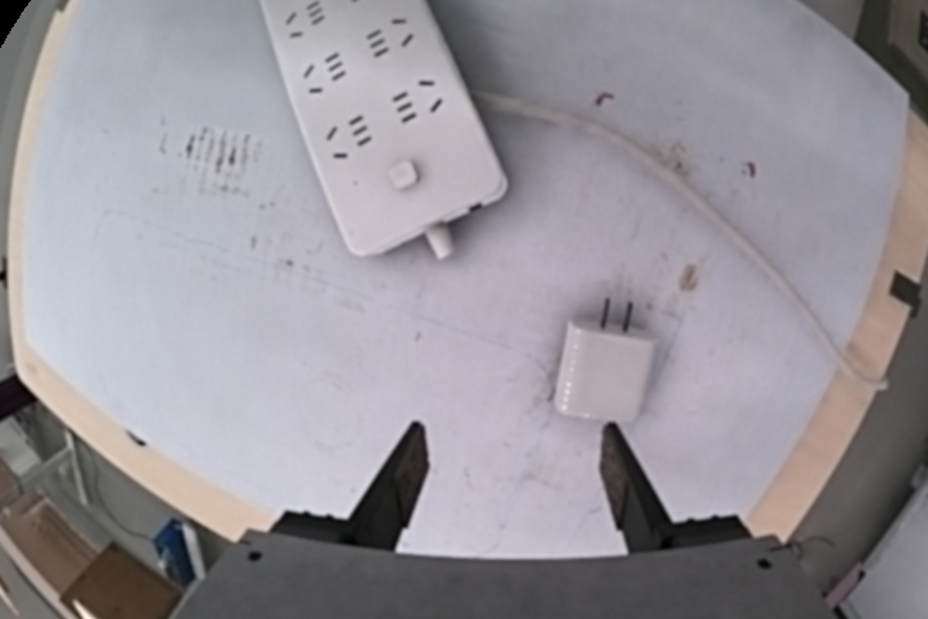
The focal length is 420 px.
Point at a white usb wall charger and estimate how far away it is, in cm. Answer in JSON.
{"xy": [615, 384], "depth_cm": 21.5}
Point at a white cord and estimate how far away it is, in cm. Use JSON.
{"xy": [648, 162], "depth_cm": 20.1}
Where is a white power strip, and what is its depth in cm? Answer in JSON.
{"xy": [405, 131], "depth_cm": 17.7}
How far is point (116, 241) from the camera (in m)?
0.214
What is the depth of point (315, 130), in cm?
17.5
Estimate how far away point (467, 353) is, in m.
0.240
